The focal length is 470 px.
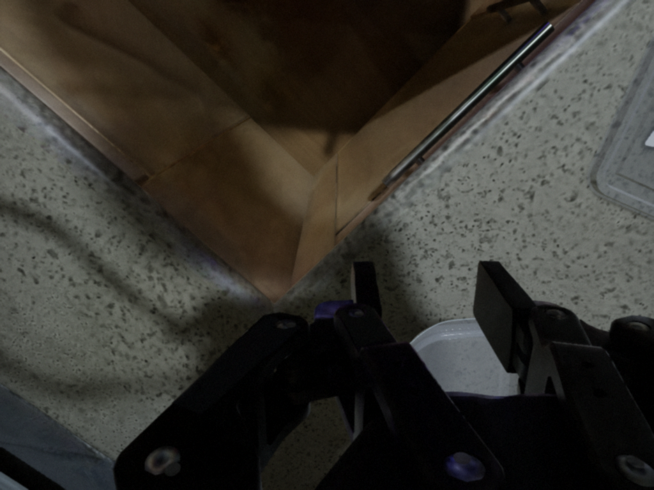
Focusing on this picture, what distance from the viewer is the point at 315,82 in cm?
120.6

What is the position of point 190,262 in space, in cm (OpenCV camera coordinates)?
(-12.9, 1.7, 44.5)

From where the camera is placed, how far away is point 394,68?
3.902 ft

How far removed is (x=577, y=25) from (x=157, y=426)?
0.420 meters

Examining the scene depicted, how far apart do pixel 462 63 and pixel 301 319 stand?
735 millimetres

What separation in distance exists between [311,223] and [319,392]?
0.659 m

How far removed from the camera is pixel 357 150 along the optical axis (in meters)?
0.936

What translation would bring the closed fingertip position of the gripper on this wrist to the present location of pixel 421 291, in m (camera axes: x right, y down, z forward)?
(0.057, 0.029, 0.279)

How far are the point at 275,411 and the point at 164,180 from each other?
47.9 cm

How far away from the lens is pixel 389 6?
1139 millimetres

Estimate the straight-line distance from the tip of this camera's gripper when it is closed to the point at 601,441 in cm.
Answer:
9.8

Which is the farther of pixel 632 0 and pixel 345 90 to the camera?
pixel 345 90

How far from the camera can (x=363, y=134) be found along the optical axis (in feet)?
3.350

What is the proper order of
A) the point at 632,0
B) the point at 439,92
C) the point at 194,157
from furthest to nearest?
the point at 439,92
the point at 194,157
the point at 632,0

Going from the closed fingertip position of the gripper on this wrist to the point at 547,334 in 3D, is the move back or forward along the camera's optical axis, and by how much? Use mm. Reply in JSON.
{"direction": "back", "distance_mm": 58}

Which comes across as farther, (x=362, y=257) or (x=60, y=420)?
(x=60, y=420)

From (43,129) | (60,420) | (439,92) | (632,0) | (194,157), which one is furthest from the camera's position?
(439,92)

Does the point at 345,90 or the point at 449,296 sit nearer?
the point at 449,296

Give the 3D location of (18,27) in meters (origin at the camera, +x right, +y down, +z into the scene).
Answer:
(-0.359, -0.254, 0.548)

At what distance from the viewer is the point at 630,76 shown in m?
0.376

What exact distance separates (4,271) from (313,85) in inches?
36.05

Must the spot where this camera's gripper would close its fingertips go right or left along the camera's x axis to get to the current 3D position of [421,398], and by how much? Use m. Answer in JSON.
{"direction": "left", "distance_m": 0.017}

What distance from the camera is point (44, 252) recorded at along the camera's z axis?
0.444m

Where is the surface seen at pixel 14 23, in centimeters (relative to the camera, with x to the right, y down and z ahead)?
(-36.4, -25.8, 54.7)

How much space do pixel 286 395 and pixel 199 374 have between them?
402 mm

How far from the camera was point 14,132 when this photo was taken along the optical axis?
404mm

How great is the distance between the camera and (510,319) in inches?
5.29
